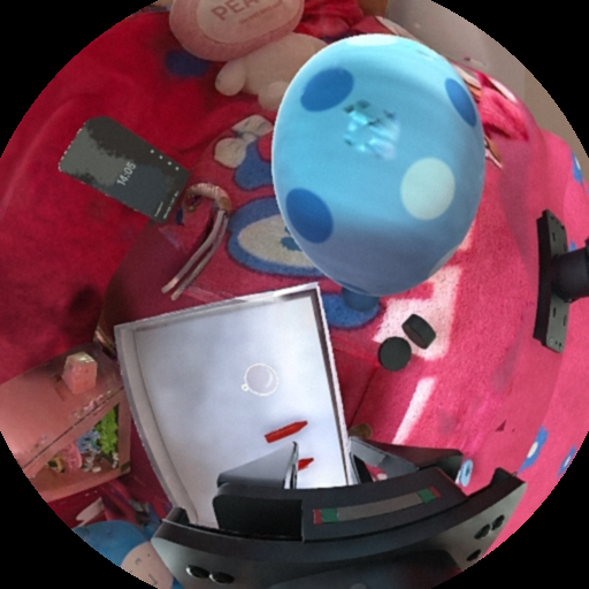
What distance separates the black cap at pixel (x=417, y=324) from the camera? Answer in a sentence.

The black cap at pixel (x=417, y=324) lies at roughly 160 mm from the camera.

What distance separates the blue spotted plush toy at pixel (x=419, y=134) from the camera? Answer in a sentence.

The blue spotted plush toy at pixel (x=419, y=134) lies at roughly 40 mm from the camera.

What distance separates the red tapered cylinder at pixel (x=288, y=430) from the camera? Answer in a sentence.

The red tapered cylinder at pixel (x=288, y=430) lies at roughly 174 mm from the camera.

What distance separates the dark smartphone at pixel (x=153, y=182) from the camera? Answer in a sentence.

The dark smartphone at pixel (x=153, y=182) lies at roughly 188 mm from the camera.

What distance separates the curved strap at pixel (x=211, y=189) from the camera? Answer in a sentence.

The curved strap at pixel (x=211, y=189) lies at roughly 204 mm from the camera.

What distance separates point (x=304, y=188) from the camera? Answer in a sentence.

Point (x=304, y=188) lies at roughly 60 mm from the camera.

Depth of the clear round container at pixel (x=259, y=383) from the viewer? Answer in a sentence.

Seen from the camera, the clear round container at pixel (x=259, y=383) lies at a depth of 187 mm.

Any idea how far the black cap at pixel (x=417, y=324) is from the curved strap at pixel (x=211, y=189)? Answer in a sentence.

Taking depth into account, the black cap at pixel (x=417, y=324) and the curved strap at pixel (x=211, y=189) are 233 mm apart.

